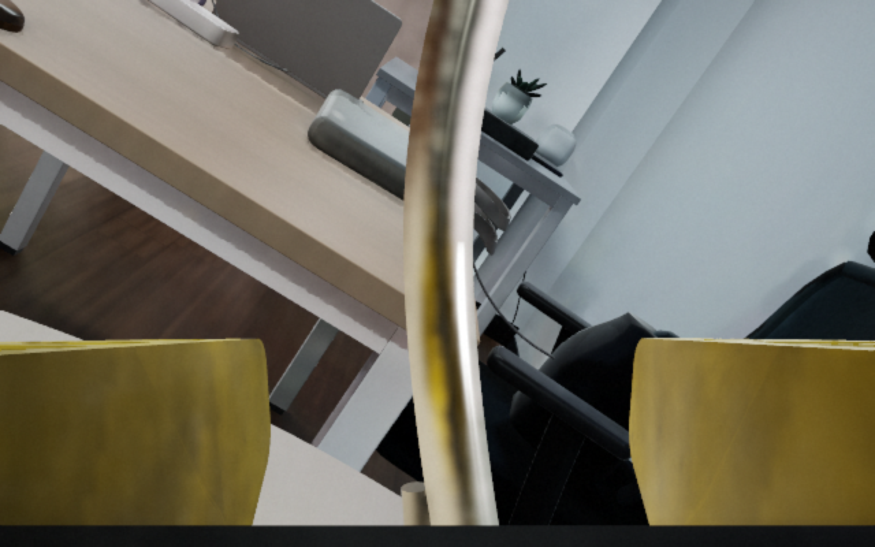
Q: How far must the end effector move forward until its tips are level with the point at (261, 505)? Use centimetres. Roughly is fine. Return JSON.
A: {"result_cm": 27}
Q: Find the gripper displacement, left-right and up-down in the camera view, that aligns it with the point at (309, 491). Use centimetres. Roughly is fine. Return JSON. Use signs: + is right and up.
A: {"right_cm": -7, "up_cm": -20}
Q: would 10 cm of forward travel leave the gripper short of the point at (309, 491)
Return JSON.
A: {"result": true}
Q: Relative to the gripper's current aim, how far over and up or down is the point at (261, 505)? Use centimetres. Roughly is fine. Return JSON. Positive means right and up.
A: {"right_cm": -9, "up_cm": -19}
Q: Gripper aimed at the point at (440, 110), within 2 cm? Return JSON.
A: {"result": false}
